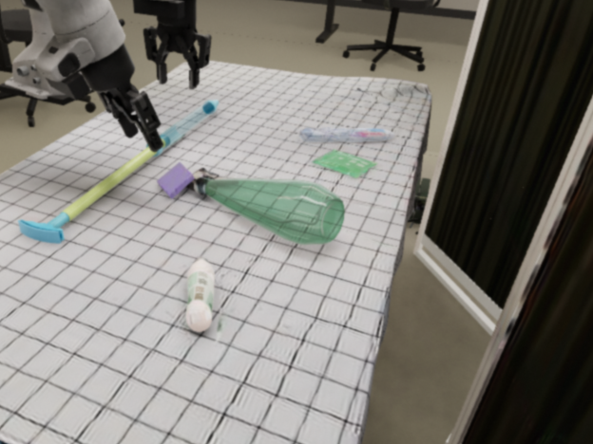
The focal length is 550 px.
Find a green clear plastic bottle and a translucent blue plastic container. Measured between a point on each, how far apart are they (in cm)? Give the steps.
Green clear plastic bottle: pixel (273, 203), depth: about 81.2 cm
Translucent blue plastic container: pixel (307, 134), depth: about 117.0 cm
Offset across the image: about 21.4 cm
Depth offset = 117.0 - 81.2 = 35.8 cm
Total distance = sqrt(offset across the image^2 + depth offset^2) = sqrt(21.4^2 + 35.8^2) = 41.7 cm
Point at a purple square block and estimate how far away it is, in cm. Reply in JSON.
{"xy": [170, 186], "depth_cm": 95.8}
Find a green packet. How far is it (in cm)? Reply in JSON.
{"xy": [350, 167], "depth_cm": 106.7}
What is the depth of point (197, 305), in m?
0.675
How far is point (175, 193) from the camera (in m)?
0.950
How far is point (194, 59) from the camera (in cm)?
109.1
